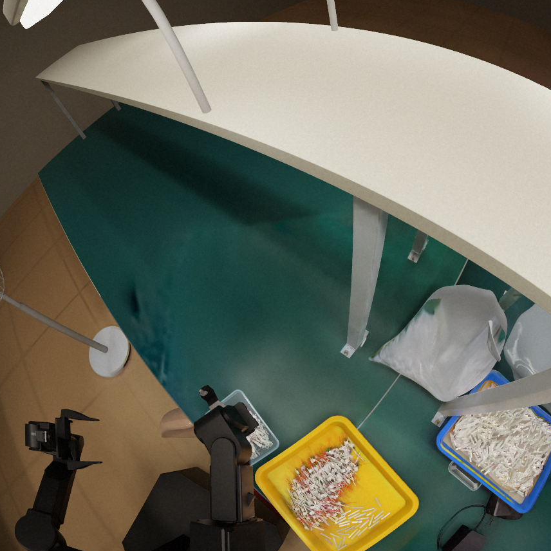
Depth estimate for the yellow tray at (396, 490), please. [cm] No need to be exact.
56
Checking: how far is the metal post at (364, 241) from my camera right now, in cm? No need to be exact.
34
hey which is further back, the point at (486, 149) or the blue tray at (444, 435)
blue tray at (444, 435)
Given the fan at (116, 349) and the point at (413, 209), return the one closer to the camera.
point at (413, 209)
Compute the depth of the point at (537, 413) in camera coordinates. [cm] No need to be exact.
51
